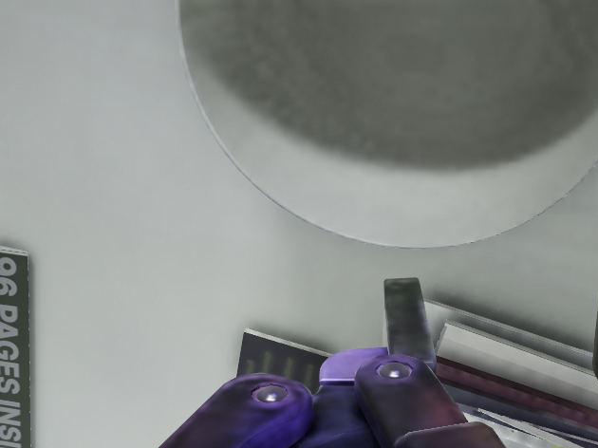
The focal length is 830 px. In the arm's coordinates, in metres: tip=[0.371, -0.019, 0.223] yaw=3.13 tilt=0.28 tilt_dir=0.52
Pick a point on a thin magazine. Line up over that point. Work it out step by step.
Thin magazine: pixel (589, 447)
Where the gripper would land: (543, 49)
Error right in the picture ≈ 0.044 m
Error up in the picture ≈ -0.189 m
Picture right, in the arm's axes = (cos(yaw), sin(yaw)) = (cos(3.13), sin(3.13)) = (-1.000, 0.012)
Picture up, in the arm's axes = (-sin(yaw), cos(yaw)) = (-0.012, -1.000)
Move = error right × picture right + error up × picture up = 0.044 × (-1.000, 0.012) + (-0.189) × (-0.012, -1.000) = (-0.042, 0.190) m
New position = tip + move = (0.371, -0.019) + (-0.042, 0.190) = (0.329, 0.171) m
Distance to move = √((-0.042)² + 0.190²) = 0.195 m
Lined up before the move (within 0.02 m)? 0.195 ≥ 0.02, so no
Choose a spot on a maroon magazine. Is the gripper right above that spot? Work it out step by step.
Maroon magazine: pixel (506, 387)
Where the gripper would land: (543, 49)
Error right in the picture ≈ 0.000 m
Error up in the picture ≈ -0.164 m
Picture right, in the arm's axes = (cos(yaw), sin(yaw)) = (cos(3.13), sin(3.13)) = (-1.000, 0.012)
Picture up, in the arm's axes = (-sin(yaw), cos(yaw)) = (-0.012, -1.000)
Move = error right × picture right + error up × picture up = 0.000 × (-1.000, 0.012) + (-0.164) × (-0.012, -1.000) = (0.002, 0.164) m
New position = tip + move = (0.371, -0.019) + (0.002, 0.164) = (0.373, 0.145) m
Distance to move = √(0.002² + 0.164²) = 0.164 m
Lined up (within 0.02 m)? 0.164 ≥ 0.02, so no
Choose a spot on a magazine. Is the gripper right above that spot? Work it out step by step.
Magazine: pixel (480, 346)
Where the gripper would land: (543, 49)
Error right in the picture ≈ -0.014 m
Error up in the picture ≈ -0.145 m
Picture right, in the arm's axes = (cos(yaw), sin(yaw)) = (cos(3.13), sin(3.13)) = (-1.000, 0.012)
Picture up, in the arm's axes = (-sin(yaw), cos(yaw)) = (-0.012, -1.000)
Move = error right × picture right + error up × picture up = -0.014 × (-1.000, 0.012) + (-0.145) × (-0.012, -1.000) = (0.016, 0.145) m
New position = tip + move = (0.371, -0.019) + (0.016, 0.145) = (0.387, 0.126) m
Distance to move = √(0.016² + 0.145²) = 0.146 m
Lined up (within 0.02 m)? 0.146 ≥ 0.02, so no
